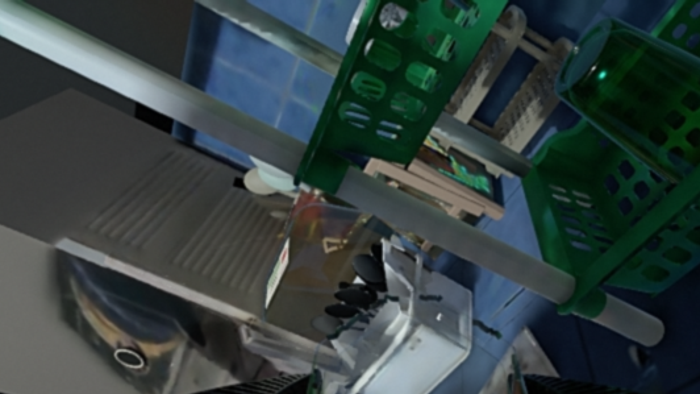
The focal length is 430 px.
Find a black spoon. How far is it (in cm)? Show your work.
Position in the image: (346, 293)
Endpoints: (334, 296), (371, 296)
Size in the image = 371 - 334 = 37 px
True size: about 5.2 cm
Distance from the camera = focal length * true size / size in the image = 430 * 5.2 / 37 = 60.4 cm
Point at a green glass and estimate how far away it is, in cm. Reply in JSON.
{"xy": [648, 96], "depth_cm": 27.9}
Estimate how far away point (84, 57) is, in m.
0.228
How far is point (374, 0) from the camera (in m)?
0.193
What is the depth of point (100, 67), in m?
0.230
